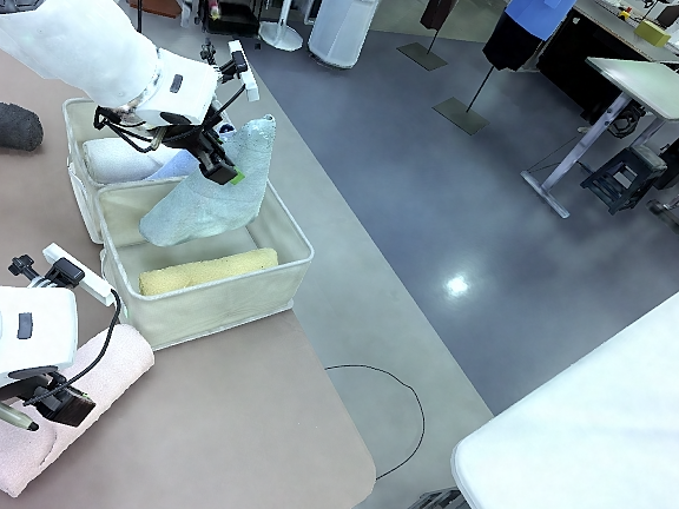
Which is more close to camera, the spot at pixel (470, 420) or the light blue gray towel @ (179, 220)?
light blue gray towel @ (179, 220)
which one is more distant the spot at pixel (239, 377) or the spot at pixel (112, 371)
spot at pixel (239, 377)
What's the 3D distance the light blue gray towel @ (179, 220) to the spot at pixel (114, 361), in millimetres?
218
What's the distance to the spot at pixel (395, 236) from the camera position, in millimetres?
2443
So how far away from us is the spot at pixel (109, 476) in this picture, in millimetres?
575
